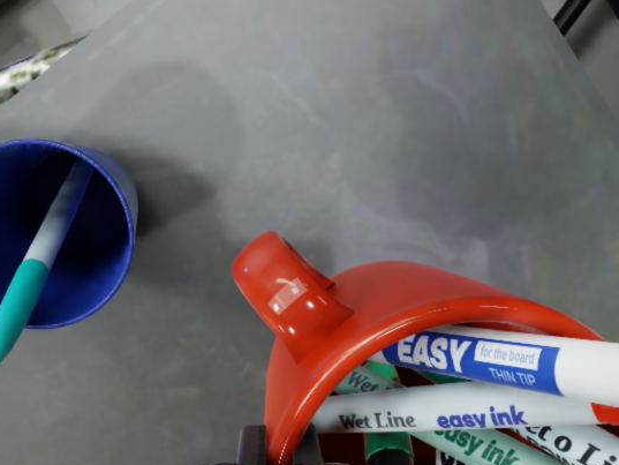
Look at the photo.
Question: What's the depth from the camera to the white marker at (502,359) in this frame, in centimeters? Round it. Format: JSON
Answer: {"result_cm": 16}

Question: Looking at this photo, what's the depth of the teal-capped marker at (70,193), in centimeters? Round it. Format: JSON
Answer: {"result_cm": 33}

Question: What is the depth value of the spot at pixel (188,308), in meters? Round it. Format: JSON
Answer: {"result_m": 0.39}

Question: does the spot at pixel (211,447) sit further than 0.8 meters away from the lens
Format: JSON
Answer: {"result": false}

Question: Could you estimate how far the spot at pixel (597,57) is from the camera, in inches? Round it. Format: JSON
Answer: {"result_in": 52}

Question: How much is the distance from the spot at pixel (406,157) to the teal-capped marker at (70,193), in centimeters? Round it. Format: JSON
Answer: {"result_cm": 18}

